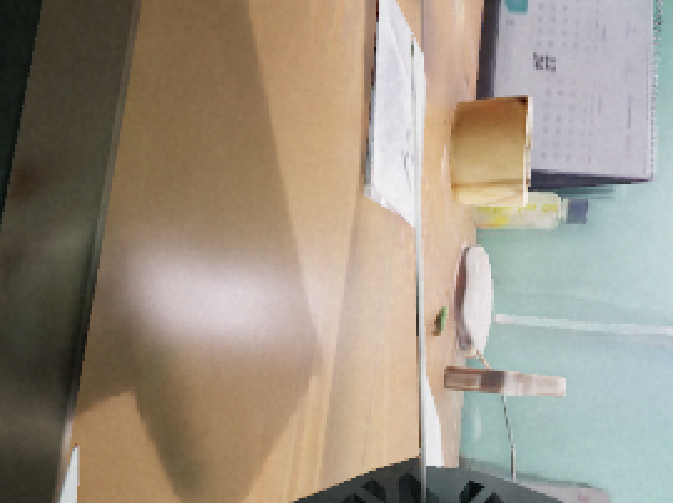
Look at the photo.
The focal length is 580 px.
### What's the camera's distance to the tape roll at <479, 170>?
19.8 inches

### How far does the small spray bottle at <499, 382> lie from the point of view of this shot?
19.8 inches

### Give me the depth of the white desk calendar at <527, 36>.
25.2 inches

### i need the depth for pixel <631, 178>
23.1 inches

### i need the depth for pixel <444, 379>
20.5 inches

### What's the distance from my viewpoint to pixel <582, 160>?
23.6 inches

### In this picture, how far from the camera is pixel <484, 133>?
19.6 inches

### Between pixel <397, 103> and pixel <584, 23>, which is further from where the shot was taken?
pixel <584, 23>

